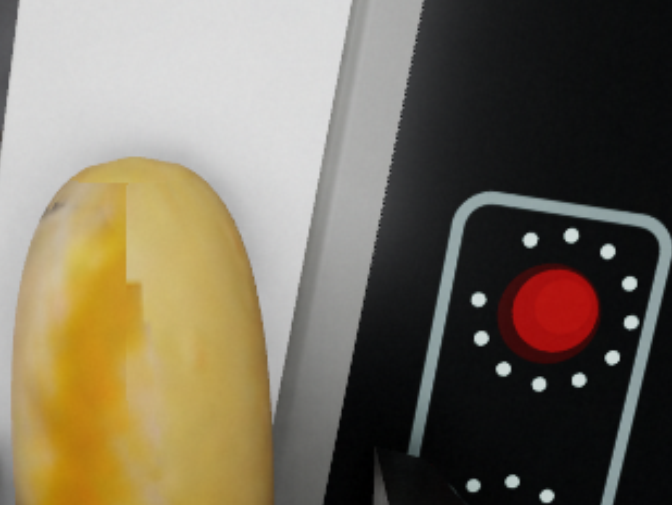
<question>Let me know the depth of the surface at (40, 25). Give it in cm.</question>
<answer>16</answer>
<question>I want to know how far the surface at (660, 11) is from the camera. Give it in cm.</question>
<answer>16</answer>
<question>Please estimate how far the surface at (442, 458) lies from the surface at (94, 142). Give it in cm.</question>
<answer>7</answer>
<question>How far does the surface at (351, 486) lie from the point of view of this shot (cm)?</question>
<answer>18</answer>
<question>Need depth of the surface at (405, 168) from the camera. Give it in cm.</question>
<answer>17</answer>
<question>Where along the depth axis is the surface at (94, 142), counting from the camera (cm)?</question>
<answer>17</answer>
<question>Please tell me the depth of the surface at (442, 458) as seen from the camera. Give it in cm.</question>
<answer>18</answer>
